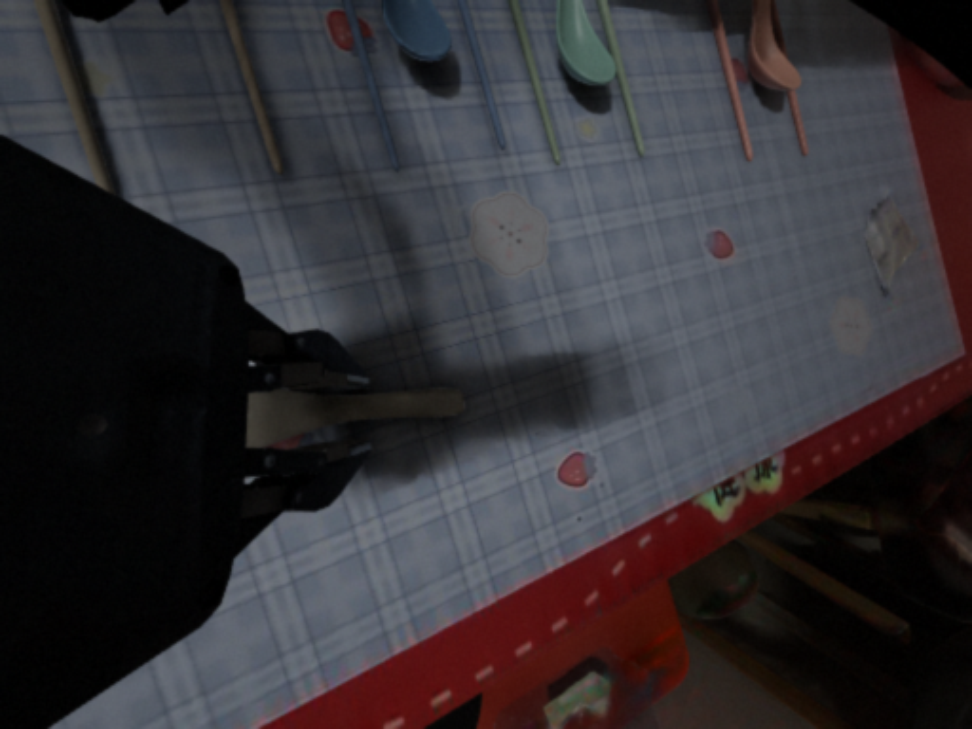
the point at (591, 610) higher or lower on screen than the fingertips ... lower
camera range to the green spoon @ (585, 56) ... 8.6 inches
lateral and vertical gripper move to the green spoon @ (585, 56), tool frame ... 5.8 inches right and 10.4 inches up
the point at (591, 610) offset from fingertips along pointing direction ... 3.3 inches
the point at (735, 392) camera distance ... 9.8 inches
